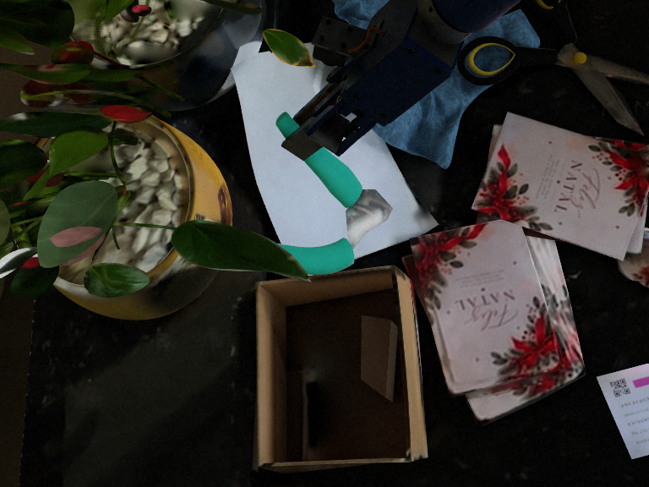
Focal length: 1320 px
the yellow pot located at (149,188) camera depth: 1088 mm
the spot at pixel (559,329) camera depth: 1188 mm
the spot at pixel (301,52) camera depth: 1040 mm
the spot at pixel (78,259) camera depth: 874 mm
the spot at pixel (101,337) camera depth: 1197 mm
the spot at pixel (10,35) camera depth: 972 mm
